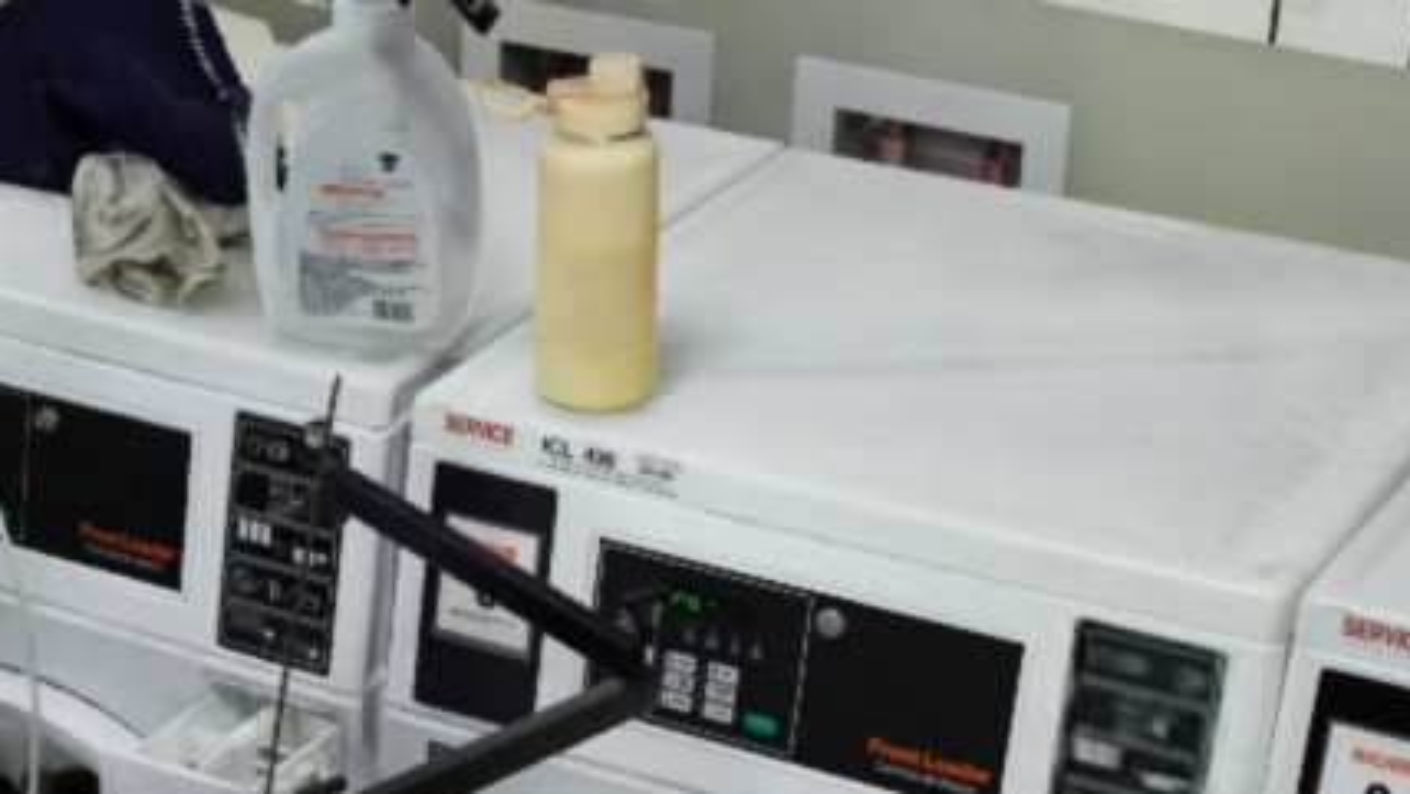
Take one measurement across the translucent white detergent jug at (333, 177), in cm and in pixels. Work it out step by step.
True size ≈ 18.7 cm
Edges: (247, 177), (480, 177)
Size in the image = 480 - 247 = 233 px
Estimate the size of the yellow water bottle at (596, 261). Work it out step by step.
True size ≈ 20.8 cm
Edges: (594, 411), (599, 138)
Size in the image = sqrt((599 - 594)^2 + (411 - 138)^2) = 273 px
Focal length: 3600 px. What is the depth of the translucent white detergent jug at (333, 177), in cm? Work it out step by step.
Depth = focal length * true size / size in the image = 3600 * 18.7 / 233 = 288.9 cm
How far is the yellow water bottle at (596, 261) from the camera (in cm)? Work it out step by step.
Depth = focal length * true size / size in the image = 3600 * 20.8 / 273 = 274.3 cm
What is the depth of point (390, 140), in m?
2.711
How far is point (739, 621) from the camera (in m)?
2.644
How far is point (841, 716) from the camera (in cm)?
262.1
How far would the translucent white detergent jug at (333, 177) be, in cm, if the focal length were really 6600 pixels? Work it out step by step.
Depth = focal length * true size / size in the image = 6600 * 18.7 / 233 = 529.7 cm
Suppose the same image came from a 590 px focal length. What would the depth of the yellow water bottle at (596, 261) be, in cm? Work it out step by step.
Depth = focal length * true size / size in the image = 590 * 20.8 / 273 = 45.0 cm
